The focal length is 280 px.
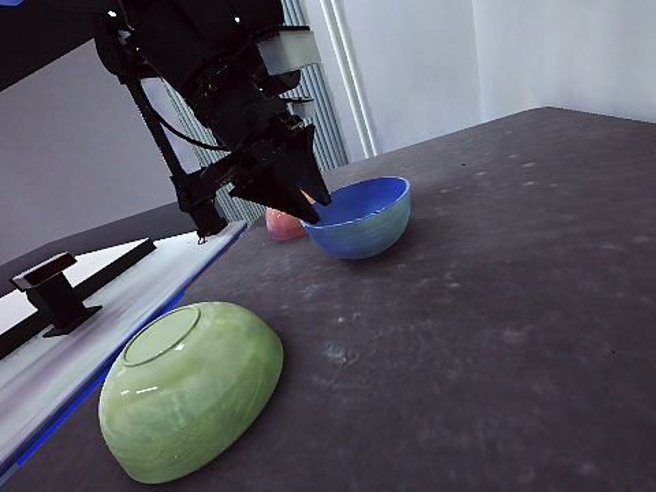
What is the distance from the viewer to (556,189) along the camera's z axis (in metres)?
0.34

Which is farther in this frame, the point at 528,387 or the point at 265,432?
the point at 265,432

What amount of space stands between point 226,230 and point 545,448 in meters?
0.71

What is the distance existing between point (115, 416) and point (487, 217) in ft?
1.33

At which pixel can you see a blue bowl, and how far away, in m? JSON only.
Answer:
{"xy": [372, 217], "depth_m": 0.300}

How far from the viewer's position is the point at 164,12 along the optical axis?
0.22 m

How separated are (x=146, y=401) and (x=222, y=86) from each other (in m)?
0.24

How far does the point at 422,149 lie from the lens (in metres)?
0.76

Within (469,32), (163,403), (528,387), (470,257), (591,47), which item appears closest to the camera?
(528,387)

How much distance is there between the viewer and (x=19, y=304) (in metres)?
0.62

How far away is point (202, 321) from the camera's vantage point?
0.24 m

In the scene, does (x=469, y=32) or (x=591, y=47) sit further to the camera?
(x=469, y=32)

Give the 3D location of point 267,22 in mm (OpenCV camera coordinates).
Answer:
(-50, -193, 249)

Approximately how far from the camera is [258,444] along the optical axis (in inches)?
8.03

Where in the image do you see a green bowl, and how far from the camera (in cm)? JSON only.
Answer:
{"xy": [182, 366], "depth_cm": 20.9}

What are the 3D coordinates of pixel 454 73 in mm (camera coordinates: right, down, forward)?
(601, -808, 1270)

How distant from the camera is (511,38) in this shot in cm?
84.6

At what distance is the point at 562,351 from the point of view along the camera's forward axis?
0.17 m

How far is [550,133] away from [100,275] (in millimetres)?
984
